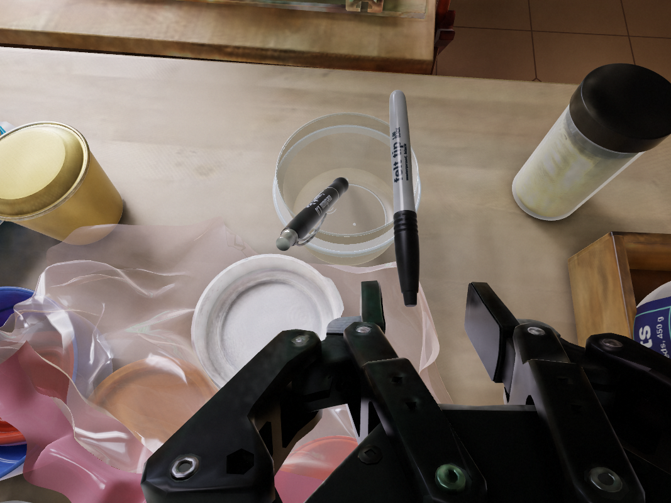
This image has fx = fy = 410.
> Distance of the grey marker at [404, 178] from the lens?
0.231 meters
> Could you check if the spice jar at [542, 188] is closer to the camera than 0.1 meters? (yes/no)
no
> The black pen at [309, 217] and the point at [227, 342]: which is further from the camera?
the point at [227, 342]
> What distance separates the point at [32, 233] from the camera?
0.314 meters
